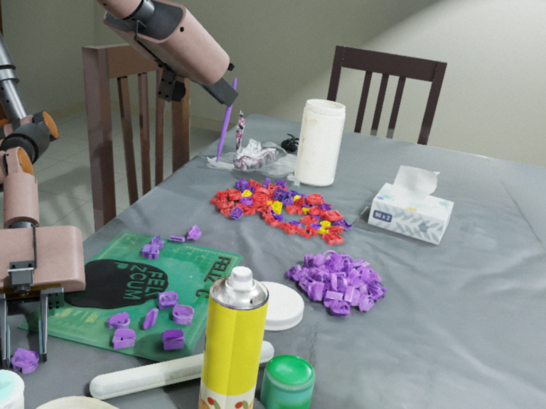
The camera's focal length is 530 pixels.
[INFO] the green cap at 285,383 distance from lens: 584 mm
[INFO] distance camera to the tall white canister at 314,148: 1243 mm
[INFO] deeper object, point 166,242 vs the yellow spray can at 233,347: point 166,242
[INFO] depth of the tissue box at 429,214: 1061 mm
